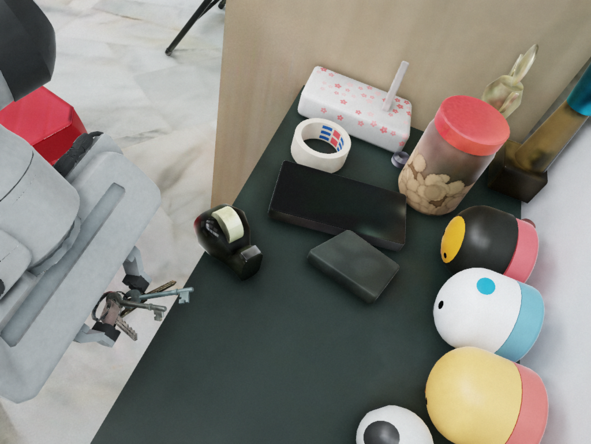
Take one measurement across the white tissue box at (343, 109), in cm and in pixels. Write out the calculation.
Real size ≈ 20.1 cm
Edges: (298, 112), (411, 106)
Apparent size = √((411 - 298)² + (112 - 106)²) = 113 px
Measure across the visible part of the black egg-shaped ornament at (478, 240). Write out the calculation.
Real size ≈ 9.6 cm
Edges: (441, 241), (517, 239)
Apparent size = √((517 - 441)² + (241 - 239)²) = 76 px
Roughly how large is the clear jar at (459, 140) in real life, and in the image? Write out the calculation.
Real size ≈ 18.2 cm
Edges: (412, 207), (487, 103)
Apparent size = √((487 - 412)² + (207 - 103)²) = 128 px
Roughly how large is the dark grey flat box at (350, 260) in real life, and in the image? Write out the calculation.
Real size ≈ 10.0 cm
Edges: (324, 242), (386, 286)
Apparent size = √((386 - 324)² + (286 - 242)²) = 76 px
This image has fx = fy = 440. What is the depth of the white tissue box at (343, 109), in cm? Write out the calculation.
Distance = focal length · real size / apparent size = 440 · 20.1 / 113 = 78.3 cm
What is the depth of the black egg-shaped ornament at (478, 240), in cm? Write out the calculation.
Distance = focal length · real size / apparent size = 440 · 9.6 / 76 = 55.6 cm
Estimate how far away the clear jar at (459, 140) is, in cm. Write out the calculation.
Distance = focal length · real size / apparent size = 440 · 18.2 / 128 = 62.6 cm
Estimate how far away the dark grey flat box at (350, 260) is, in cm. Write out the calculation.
Distance = focal length · real size / apparent size = 440 · 10.0 / 76 = 57.9 cm
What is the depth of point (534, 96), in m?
0.719
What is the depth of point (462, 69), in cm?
72.7
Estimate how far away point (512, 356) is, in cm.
49.9
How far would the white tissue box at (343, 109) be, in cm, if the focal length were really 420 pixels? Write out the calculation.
Distance = focal length · real size / apparent size = 420 · 20.1 / 113 = 74.7 cm
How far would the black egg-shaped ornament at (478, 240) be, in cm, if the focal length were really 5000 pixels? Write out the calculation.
Distance = focal length · real size / apparent size = 5000 · 9.6 / 76 = 631.6 cm
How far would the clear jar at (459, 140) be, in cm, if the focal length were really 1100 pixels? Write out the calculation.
Distance = focal length · real size / apparent size = 1100 · 18.2 / 128 = 156.4 cm
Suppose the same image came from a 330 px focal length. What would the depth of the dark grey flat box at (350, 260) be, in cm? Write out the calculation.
Distance = focal length · real size / apparent size = 330 · 10.0 / 76 = 43.4 cm
